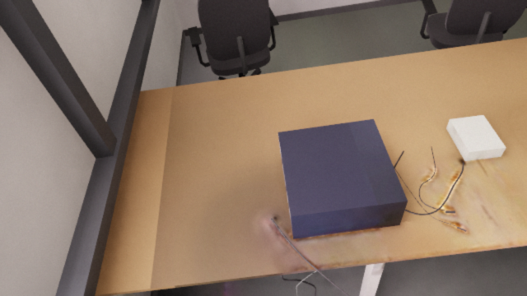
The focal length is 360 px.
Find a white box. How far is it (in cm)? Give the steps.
Pixel: (476, 136)
Opposite edges: (464, 117), (487, 158)
Size in the image = sqrt((487 - 464)^2 + (158 - 117)^2) = 47 px
Physical size ≈ 20.9 cm
Distance = focal length * physical size / size in the image = 360 * 20.9 / 47 = 160.1 cm
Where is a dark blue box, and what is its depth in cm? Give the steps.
Pixel: (324, 170)
Opposite edges: (285, 186), (395, 170)
Size in the image = sqrt((395 - 285)^2 + (186 - 170)^2) = 111 px
Physical size ≈ 41.3 cm
Distance = focal length * physical size / size in the image = 360 * 41.3 / 111 = 133.9 cm
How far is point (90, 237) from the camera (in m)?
1.357
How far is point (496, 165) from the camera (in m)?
1.527
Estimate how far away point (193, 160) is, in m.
1.742
